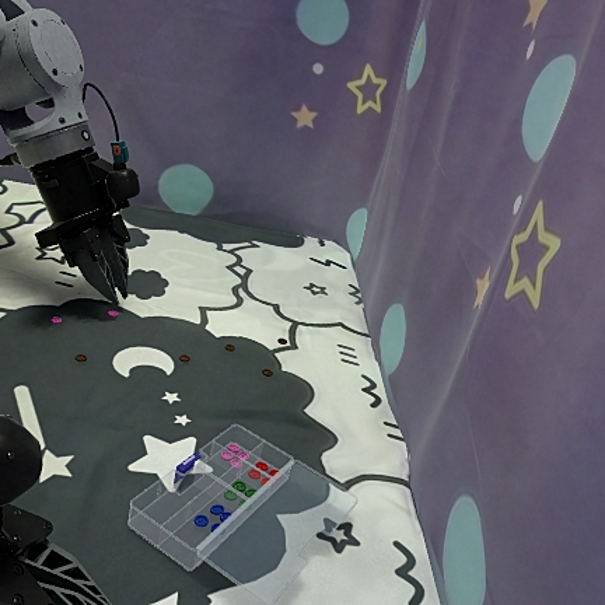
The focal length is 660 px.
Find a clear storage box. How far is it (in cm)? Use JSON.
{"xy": [252, 548], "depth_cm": 46.4}
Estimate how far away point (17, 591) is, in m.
0.276
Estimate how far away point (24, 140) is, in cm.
63.6
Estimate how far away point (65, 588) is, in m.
0.310
